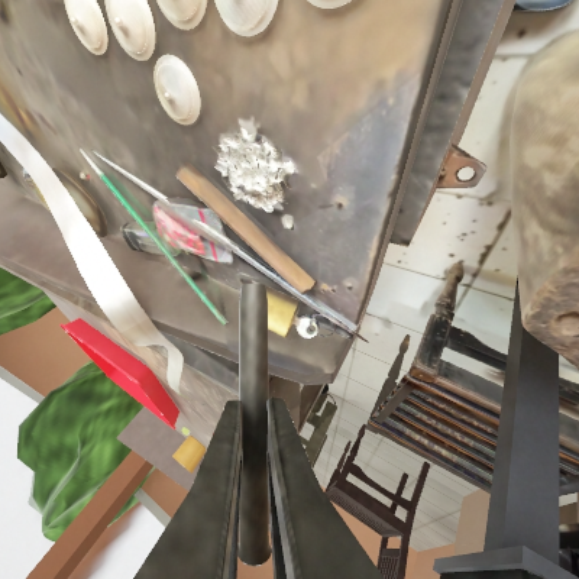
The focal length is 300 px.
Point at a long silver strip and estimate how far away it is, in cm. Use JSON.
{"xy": [106, 285], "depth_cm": 21.0}
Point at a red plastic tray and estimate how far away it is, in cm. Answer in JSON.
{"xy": [91, 343], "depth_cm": 58.9}
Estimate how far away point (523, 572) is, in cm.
22.4
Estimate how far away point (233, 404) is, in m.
0.092
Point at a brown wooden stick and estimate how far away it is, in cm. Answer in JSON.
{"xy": [275, 256], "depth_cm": 16.5}
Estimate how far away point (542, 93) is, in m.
0.438
